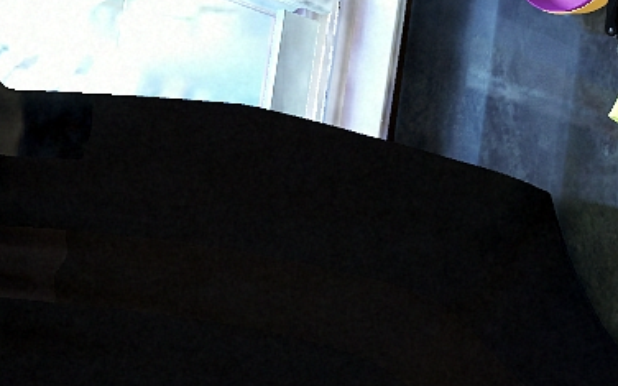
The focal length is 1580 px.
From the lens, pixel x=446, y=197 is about 1.5 meters away.
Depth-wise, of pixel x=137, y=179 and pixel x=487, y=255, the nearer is pixel x=137, y=179.
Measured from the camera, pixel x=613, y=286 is 1.6 meters away.
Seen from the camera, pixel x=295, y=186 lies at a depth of 1.4 meters.
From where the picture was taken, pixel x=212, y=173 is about 1.4 meters away.
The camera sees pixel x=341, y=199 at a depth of 1.5 meters.
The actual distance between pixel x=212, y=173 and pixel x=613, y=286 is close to 0.5 meters.
